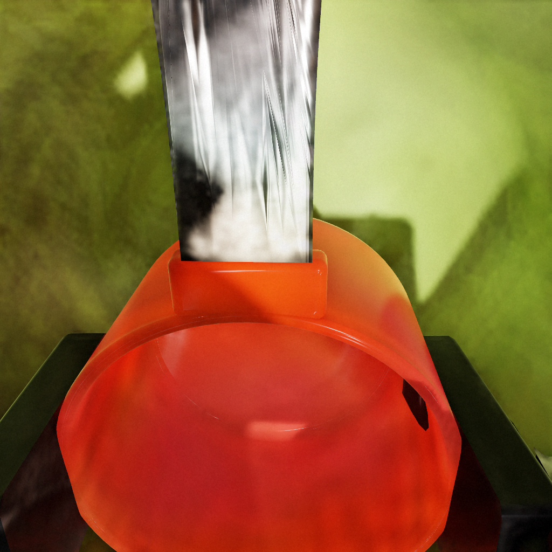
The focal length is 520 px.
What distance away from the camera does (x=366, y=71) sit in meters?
0.118

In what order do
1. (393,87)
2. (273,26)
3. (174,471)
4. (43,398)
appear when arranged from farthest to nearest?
(393,87), (174,471), (43,398), (273,26)

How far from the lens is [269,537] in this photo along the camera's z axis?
8.7cm

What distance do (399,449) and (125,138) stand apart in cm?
9.1

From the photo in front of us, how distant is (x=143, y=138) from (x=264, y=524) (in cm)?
8.8

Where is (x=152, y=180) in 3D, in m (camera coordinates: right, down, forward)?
(-0.030, -0.023, 0.127)

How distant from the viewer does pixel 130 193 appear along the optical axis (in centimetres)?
12.7

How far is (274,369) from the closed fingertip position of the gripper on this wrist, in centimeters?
0.7

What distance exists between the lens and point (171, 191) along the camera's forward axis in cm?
12.7

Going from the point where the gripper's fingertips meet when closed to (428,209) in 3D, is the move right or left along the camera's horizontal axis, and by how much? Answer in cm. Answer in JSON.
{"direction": "right", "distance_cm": 3.9}

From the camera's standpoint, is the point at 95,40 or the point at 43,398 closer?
the point at 43,398

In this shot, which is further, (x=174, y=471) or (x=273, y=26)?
(x=174, y=471)

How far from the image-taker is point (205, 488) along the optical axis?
0.302 ft

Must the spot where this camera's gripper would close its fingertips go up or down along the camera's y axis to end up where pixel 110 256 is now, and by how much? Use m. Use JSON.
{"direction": "up", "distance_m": 0.021}

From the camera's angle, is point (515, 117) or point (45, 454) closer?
point (45, 454)

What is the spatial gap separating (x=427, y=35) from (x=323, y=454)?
0.283 ft

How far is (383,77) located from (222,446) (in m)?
0.087

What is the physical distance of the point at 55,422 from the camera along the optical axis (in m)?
0.065

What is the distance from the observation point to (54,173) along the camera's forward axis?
4.64 inches

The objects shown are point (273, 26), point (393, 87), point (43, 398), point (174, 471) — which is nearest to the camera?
point (273, 26)

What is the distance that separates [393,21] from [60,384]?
0.308 ft

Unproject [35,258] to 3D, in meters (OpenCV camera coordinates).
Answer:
(-0.054, -0.004, 0.118)

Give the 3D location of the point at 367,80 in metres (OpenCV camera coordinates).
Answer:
(0.021, -0.045, 0.119)

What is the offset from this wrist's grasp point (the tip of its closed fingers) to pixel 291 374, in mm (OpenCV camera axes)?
(5, 2, 7)

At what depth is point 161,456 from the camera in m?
0.091

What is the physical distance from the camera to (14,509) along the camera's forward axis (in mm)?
55
